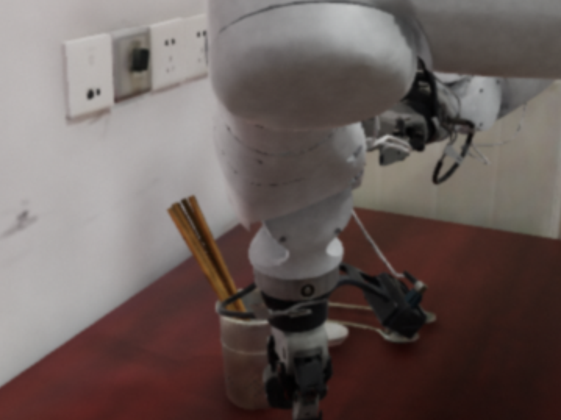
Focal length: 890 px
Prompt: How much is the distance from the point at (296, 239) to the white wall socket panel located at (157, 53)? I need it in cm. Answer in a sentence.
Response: A string stretched from the point at (296, 239) to the white wall socket panel located at (157, 53) would measure 57 centimetres.

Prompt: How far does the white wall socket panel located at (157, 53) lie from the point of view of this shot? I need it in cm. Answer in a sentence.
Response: The white wall socket panel located at (157, 53) lies at roughly 120 centimetres from the camera.

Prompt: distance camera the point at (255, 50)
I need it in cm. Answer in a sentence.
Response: The point at (255, 50) lies at roughly 39 centimetres from the camera.

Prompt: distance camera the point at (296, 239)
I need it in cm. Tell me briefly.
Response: The point at (296, 239) is at a depth of 71 centimetres.

